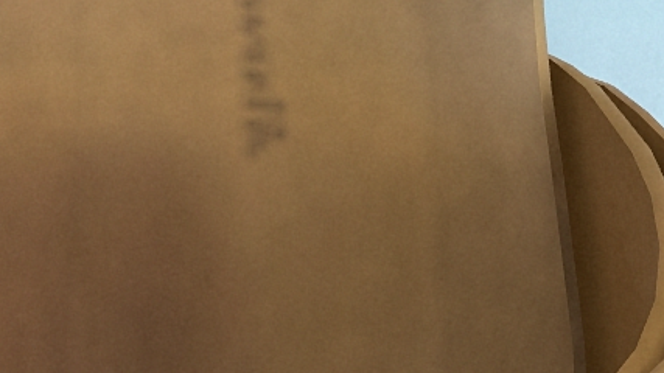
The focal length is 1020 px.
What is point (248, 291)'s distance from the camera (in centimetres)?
11.4

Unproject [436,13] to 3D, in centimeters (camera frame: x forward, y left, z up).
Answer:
(11.9, -1.2, 2.0)

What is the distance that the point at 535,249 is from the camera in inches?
4.37

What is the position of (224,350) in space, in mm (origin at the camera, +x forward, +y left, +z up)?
(112, 12, -18)

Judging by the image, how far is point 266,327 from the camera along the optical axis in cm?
11.3

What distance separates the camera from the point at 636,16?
20.4cm

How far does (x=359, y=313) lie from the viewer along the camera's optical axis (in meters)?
0.114

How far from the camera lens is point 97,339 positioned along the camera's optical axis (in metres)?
0.111

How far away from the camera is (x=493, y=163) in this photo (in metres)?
0.114

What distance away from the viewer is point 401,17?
0.119 m

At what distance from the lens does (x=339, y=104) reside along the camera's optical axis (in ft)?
0.386
